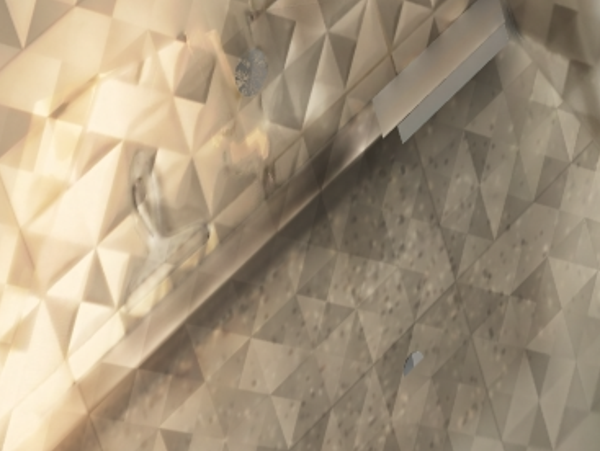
Question: How far off is the surface at (465, 13) from the surface at (445, 41)?
A: 0.05 meters
B: 0.02 meters
C: 0.01 meters
D: 0.03 meters
Answer: A

Question: How far off is the surface at (407, 97) from whoever took this picture?
A: 8.45 meters
B: 17.36 meters
C: 4.12 meters
D: 35.64 meters
Answer: C

Question: So how far away from us is the surface at (445, 41) in this picture?
A: 4.15 meters
B: 2.15 meters
C: 1.11 meters
D: 0.58 meters
Answer: A

Question: Estimate the camera's range to the surface at (420, 61).
A: 2.22 meters
B: 1.19 meters
C: 4.12 meters
Answer: C

